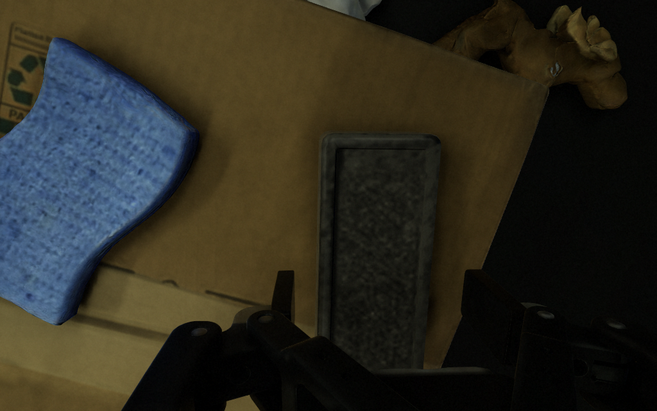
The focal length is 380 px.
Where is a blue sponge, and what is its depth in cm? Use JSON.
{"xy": [74, 161], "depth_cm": 16.4}
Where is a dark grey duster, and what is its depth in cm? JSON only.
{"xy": [391, 221], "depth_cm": 16.4}
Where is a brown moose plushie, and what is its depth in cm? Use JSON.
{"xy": [548, 51], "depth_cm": 39.2}
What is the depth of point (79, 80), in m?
0.155
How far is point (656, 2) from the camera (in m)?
0.436
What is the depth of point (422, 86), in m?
0.183
